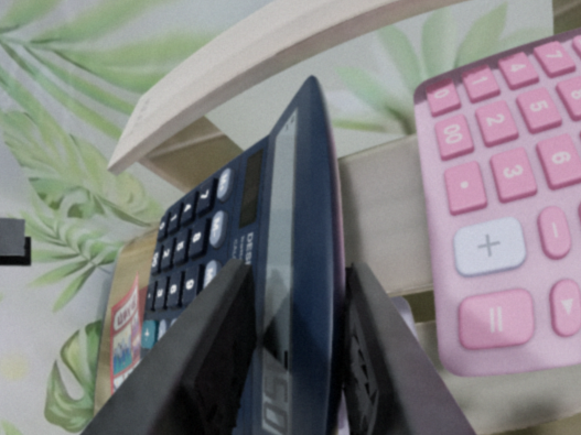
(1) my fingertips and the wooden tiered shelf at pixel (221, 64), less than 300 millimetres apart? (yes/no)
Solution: yes
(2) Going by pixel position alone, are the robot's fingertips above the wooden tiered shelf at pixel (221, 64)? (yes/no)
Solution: no
